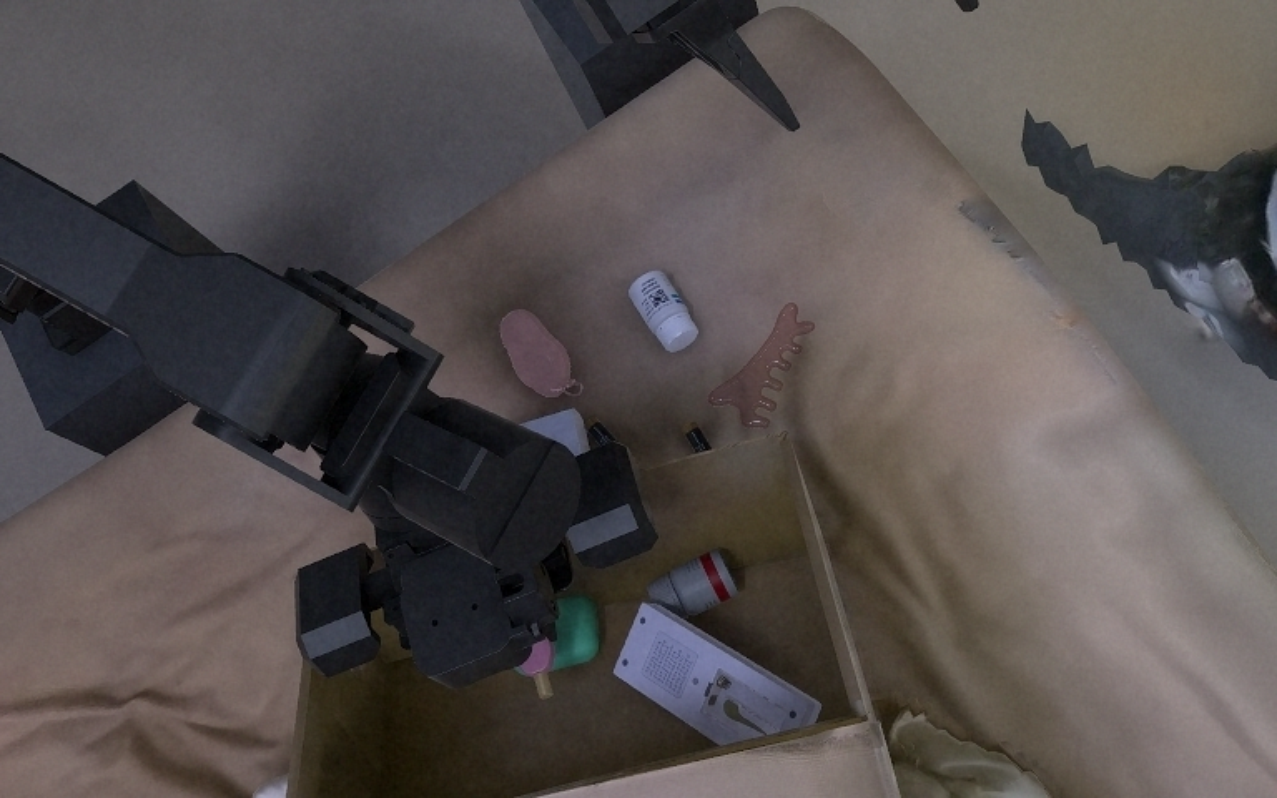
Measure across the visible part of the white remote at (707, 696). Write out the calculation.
Physical size ~ 4.7 cm
Endpoints: (690, 725), (735, 651)
Apparent size = sqrt((735 - 690)**2 + (725 - 651)**2) = 87 px
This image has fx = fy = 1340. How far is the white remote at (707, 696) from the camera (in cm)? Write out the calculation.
Depth = focal length * physical size / apparent size = 1340 * 4.7 / 87 = 72.4 cm
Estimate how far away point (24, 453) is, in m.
1.482
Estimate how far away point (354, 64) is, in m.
1.544
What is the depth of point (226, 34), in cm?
160.0
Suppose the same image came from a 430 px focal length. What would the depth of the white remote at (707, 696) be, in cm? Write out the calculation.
Depth = focal length * physical size / apparent size = 430 * 4.7 / 87 = 23.2 cm
